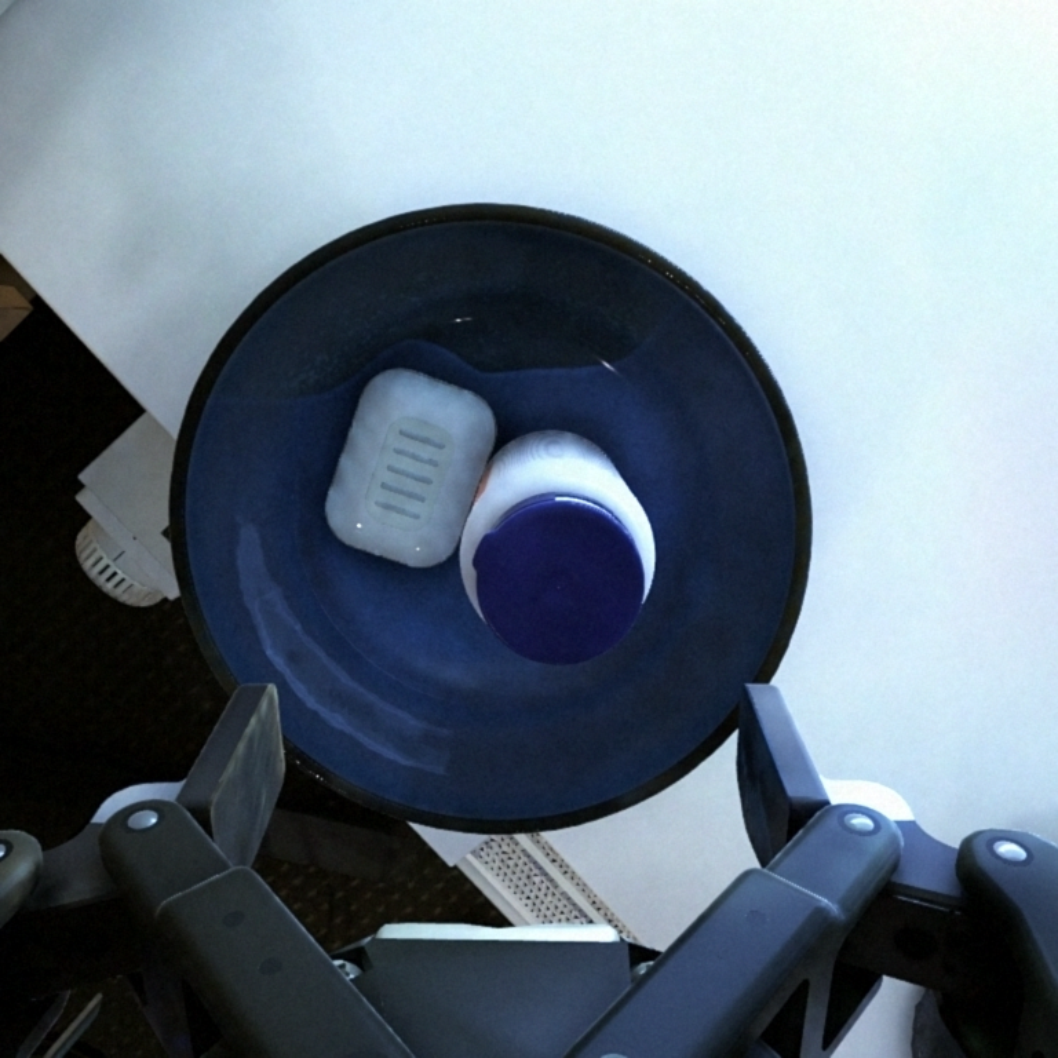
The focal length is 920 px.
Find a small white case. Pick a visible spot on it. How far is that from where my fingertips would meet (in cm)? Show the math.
Where the fingertips would meet: at (511, 693), depth ≈ 18.8 cm
Small white case: at (391, 489), depth ≈ 29.1 cm
Forward = object depth − fingertip depth = 29.1 − 18.8 = 10.3 cm
Right of the fingertips ≈ -4.0 cm
Down from the fingertips ≈ -4.6 cm
Straight-line distance = √(forward² + right² + down²) = √(10.3² + (-4.0)² + (-4.6)²) = 12.0 cm
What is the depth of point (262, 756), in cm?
16.3
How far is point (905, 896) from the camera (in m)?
0.124
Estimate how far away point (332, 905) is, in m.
1.224
